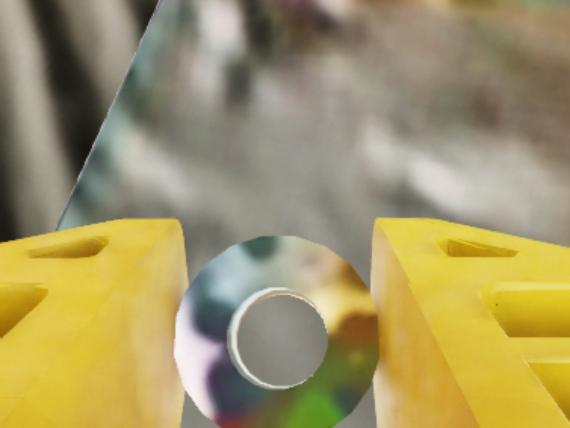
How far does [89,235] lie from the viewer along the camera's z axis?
0.072m

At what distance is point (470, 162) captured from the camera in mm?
110

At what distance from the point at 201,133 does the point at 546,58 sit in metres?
0.044

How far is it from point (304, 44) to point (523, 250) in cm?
5.4

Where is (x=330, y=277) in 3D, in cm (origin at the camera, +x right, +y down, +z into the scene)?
(0.4, 0.6, 7.9)

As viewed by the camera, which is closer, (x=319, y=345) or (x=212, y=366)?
(x=212, y=366)

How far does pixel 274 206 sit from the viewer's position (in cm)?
10.9

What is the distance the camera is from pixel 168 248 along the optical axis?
75mm

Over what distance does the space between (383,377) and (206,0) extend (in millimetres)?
58

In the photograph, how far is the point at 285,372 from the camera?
10.6 cm

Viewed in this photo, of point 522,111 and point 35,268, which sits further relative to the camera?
point 522,111

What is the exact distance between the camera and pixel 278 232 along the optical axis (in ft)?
0.357

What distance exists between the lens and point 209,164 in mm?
111

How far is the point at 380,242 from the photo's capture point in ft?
0.247

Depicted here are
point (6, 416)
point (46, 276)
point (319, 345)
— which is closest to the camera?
point (6, 416)

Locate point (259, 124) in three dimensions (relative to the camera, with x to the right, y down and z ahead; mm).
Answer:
(-3, -11, 111)

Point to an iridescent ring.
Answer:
(236, 294)
